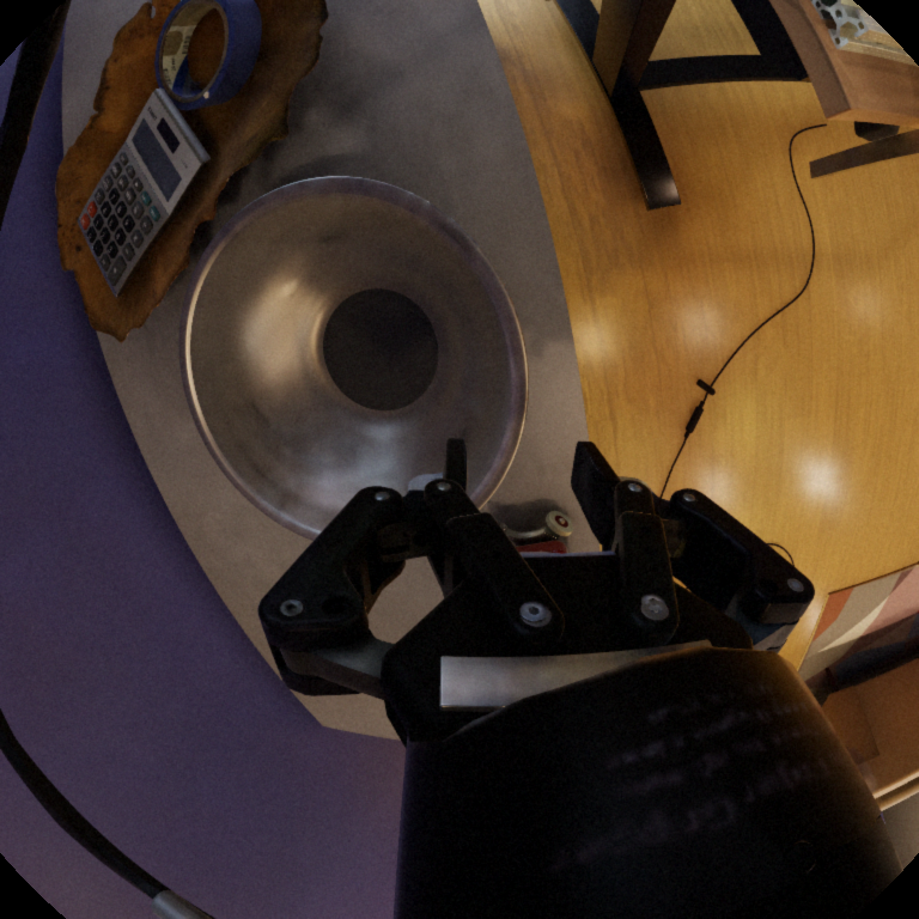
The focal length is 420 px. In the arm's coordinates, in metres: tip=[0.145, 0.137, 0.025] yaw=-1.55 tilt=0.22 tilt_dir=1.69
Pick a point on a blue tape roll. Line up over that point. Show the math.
Blue tape roll: at (244, 61)
Going straight down, the gripper lands at: (530, 390)
Error right in the picture ≈ -0.186 m
Error up in the picture ≈ 0.227 m
Picture right, in the arm's axes = (cos(yaw), sin(yaw)) = (cos(-1.55), sin(-1.55)) = (0.021, -1.000)
Picture up, in the arm's axes = (-sin(yaw), cos(yaw)) = (1.000, 0.021)
Move = error right × picture right + error up × picture up = -0.186 × (0.021, -1.000) + 0.227 × (1.000, 0.021) = (0.223, 0.191) m
Goal = tip + move = (0.145, 0.137) + (0.223, 0.191) = (0.368, 0.328) m
Length of the move = √(0.223² + 0.191²) = 0.294 m
Lined up to begin with (within 0.02 m)? 0.294 ≥ 0.02, so no
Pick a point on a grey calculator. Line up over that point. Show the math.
Grey calculator: at (171, 148)
Going straight down, the gripper lands at: (530, 390)
Error right in the picture ≈ -0.244 m
Error up in the picture ≈ 0.175 m
Picture right, in the arm's axes = (cos(yaw), sin(yaw)) = (cos(-1.55), sin(-1.55)) = (0.021, -1.000)
Picture up, in the arm's axes = (-sin(yaw), cos(yaw)) = (1.000, 0.021)
Move = error right × picture right + error up × picture up = -0.244 × (0.021, -1.000) + 0.175 × (1.000, 0.021) = (0.170, 0.248) m
Goal = tip + move = (0.145, 0.137) + (0.170, 0.248) = (0.315, 0.385) m
Length of the move = √(0.170² + 0.248²) = 0.301 m
Lined up to begin with (within 0.02 m)? 0.301 ≥ 0.02, so no
